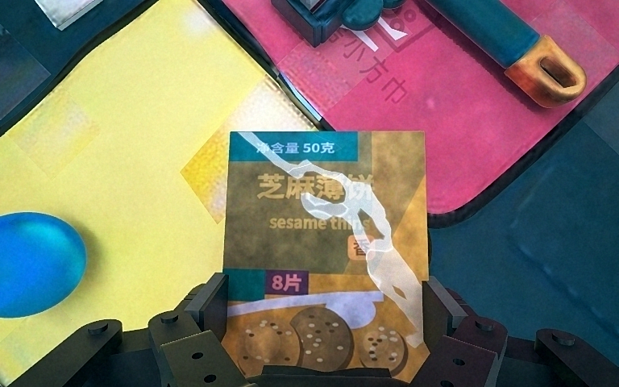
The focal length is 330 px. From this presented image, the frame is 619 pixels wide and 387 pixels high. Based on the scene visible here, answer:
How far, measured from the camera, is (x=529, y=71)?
216 mm

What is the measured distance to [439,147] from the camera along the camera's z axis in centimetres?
23.8

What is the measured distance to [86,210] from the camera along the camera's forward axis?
0.238 meters

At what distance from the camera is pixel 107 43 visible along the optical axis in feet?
0.816

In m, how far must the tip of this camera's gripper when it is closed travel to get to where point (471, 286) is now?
0.139

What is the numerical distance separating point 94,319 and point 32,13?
0.238m

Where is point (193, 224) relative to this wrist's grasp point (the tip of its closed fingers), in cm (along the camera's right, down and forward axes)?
(-8.9, -2.2, 8.9)

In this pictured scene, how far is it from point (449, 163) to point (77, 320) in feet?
0.938

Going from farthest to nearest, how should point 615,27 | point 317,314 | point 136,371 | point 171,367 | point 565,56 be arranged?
point 615,27
point 565,56
point 317,314
point 136,371
point 171,367

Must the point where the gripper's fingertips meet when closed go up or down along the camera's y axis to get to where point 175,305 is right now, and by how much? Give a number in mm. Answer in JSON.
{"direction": "down", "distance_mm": 34}

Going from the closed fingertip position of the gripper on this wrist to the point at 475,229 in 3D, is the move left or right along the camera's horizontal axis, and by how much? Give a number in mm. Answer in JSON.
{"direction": "right", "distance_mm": 113}

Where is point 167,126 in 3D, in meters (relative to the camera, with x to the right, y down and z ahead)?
(-0.105, -0.050, 0.243)

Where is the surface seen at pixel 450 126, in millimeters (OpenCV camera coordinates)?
(102, -48, 239)

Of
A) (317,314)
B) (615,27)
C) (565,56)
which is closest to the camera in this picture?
(317,314)

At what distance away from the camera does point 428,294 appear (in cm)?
12.4

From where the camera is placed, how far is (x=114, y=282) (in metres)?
0.233

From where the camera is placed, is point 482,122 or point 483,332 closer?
point 483,332

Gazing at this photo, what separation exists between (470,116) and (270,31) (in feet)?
0.526

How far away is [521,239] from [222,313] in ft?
0.699

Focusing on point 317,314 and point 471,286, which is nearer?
point 317,314

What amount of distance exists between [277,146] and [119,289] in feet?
0.571

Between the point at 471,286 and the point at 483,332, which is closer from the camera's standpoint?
the point at 483,332

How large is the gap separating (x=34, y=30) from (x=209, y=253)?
220 mm

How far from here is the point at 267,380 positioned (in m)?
0.075

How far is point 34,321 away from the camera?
0.761ft

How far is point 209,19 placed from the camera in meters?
0.249

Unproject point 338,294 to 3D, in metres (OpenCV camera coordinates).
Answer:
(0.012, 0.041, 0.133)
